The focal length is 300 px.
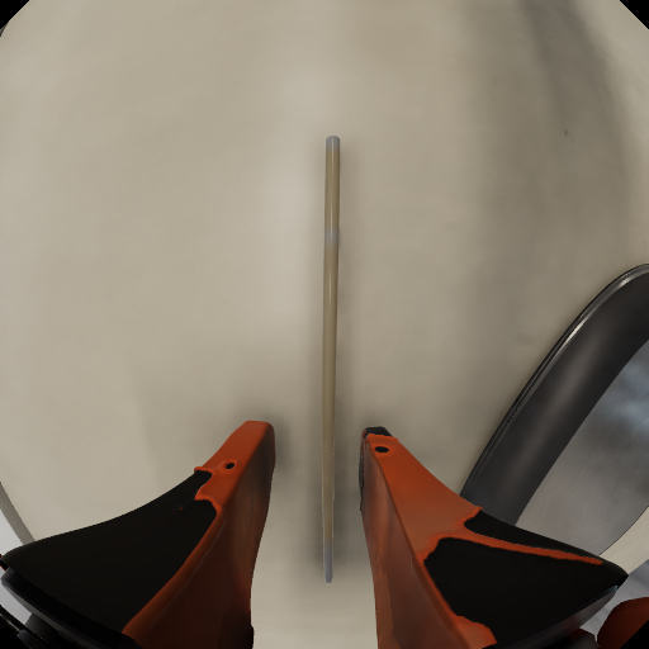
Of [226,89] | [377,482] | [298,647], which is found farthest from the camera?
[298,647]

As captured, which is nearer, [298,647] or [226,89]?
[226,89]

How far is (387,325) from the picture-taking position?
9.9 cm

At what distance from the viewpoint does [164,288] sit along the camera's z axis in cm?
9.7

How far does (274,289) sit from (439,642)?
9.5 centimetres

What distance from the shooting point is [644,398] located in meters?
0.088

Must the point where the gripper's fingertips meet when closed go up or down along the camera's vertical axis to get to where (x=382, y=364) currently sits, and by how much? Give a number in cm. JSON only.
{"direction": "up", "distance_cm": 2.8}

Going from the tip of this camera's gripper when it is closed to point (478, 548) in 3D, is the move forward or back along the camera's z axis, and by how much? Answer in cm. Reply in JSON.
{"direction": "back", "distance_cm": 5.5}

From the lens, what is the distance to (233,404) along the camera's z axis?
0.105 meters

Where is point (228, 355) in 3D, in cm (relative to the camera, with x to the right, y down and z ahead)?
(-3.3, 1.1, 10.1)

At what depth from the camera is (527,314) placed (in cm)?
9.8

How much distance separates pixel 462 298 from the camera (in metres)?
0.097

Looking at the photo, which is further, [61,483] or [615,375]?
[61,483]

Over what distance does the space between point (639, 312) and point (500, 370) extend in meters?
0.080

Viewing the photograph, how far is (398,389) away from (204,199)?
94 mm

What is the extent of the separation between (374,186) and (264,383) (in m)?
0.076

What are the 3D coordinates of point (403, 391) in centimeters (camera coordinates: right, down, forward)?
(2.8, 2.4, 10.4)

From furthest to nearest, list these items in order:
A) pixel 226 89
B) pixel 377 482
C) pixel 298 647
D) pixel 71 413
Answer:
pixel 298 647, pixel 71 413, pixel 226 89, pixel 377 482

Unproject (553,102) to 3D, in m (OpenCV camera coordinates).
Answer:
(0.099, -0.097, 0.078)

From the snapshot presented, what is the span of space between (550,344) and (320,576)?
0.167 m

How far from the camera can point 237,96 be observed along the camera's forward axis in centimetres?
8.2

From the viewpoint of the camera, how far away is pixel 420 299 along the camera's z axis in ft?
0.319

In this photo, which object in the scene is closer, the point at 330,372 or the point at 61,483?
the point at 330,372

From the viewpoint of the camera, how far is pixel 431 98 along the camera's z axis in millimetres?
82

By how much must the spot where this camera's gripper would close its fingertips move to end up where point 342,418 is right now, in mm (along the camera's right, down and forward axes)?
(9, -7, 22)

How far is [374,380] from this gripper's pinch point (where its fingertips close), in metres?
0.035

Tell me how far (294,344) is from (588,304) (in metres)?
0.124
